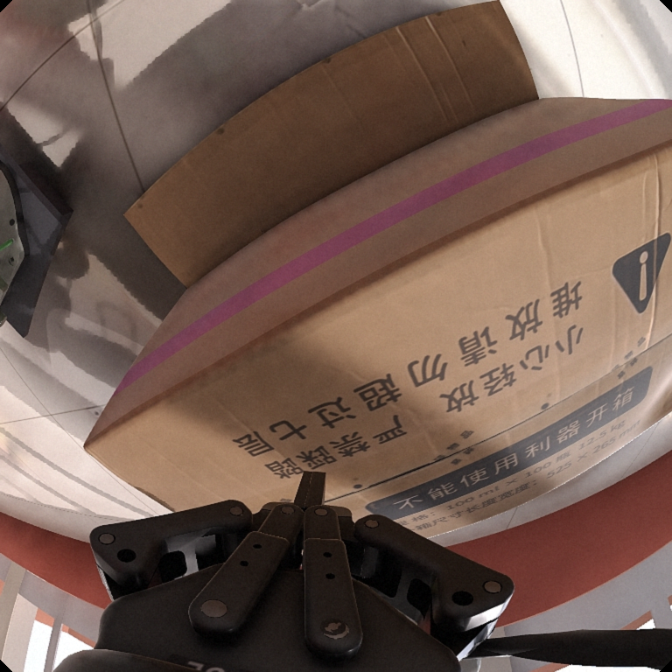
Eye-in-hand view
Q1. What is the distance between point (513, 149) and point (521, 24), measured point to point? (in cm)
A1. 28.9 centimeters

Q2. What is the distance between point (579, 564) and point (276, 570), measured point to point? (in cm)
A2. 144.8 centimeters

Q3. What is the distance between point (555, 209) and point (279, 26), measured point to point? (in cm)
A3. 35.1 centimeters

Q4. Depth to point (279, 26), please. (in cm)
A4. 23.3 centimeters

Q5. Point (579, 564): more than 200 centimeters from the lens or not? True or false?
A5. false

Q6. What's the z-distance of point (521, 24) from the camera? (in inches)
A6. 8.4 inches

